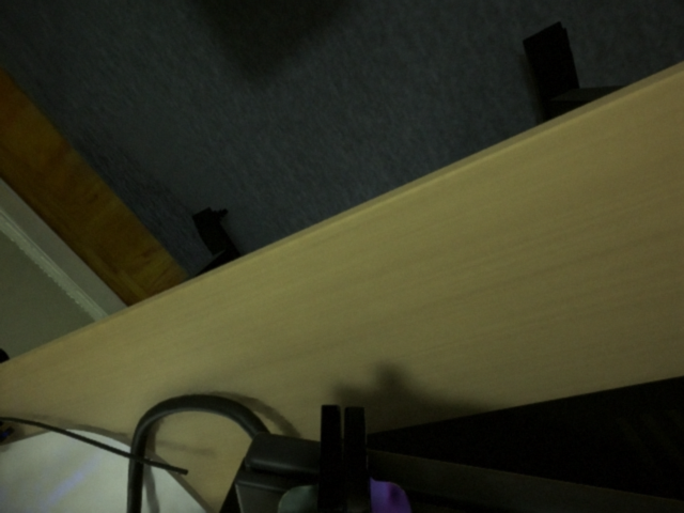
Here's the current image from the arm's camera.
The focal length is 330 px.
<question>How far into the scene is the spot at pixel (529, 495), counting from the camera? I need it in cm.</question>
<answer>Approximately 11.7 centimetres.</answer>
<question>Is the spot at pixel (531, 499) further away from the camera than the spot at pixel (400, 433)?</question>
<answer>No.</answer>
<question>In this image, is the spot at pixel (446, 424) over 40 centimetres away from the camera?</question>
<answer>No.</answer>
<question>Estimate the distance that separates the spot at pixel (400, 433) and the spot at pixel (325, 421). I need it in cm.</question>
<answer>Around 15.6 centimetres, point to point.</answer>
